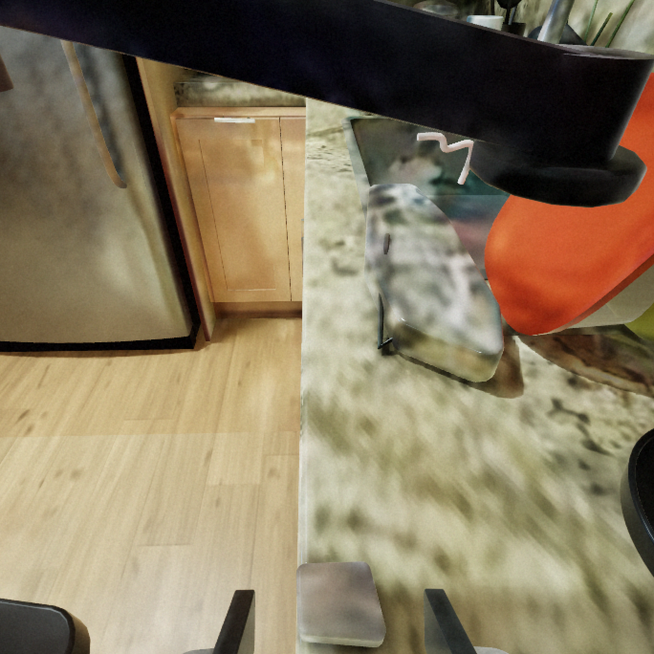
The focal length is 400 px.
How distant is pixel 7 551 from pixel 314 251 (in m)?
1.14

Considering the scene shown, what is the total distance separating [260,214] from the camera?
4.411ft

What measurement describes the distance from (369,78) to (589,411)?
0.27 m

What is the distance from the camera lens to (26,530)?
40.26 inches

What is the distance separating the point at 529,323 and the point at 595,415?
0.08 meters

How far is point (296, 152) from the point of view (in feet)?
3.97

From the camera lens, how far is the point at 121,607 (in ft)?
2.95

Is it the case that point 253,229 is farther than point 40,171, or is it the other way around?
point 253,229

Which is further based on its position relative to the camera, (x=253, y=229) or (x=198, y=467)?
(x=253, y=229)

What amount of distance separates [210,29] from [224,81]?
129.5cm

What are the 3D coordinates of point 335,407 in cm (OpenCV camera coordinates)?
(0.6, 5.4, 27.2)

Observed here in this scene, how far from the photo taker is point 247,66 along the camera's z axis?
0.10 metres

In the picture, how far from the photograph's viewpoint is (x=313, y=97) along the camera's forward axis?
10.7 cm

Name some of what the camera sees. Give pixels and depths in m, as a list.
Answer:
- grey-brown square block (349, 619): 0.170 m

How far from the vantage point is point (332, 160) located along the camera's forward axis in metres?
0.66

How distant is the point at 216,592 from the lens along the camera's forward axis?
926 mm

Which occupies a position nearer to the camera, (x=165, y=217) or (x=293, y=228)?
(x=165, y=217)

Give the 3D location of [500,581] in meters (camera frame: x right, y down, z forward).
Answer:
(0.083, 0.122, 0.195)
